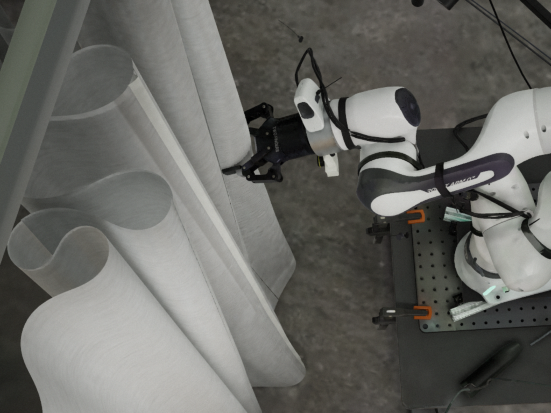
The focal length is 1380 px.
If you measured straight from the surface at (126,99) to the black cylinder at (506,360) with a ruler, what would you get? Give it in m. 1.71 meters
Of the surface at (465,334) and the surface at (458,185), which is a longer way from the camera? The surface at (465,334)
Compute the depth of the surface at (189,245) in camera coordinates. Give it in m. 1.43 meters
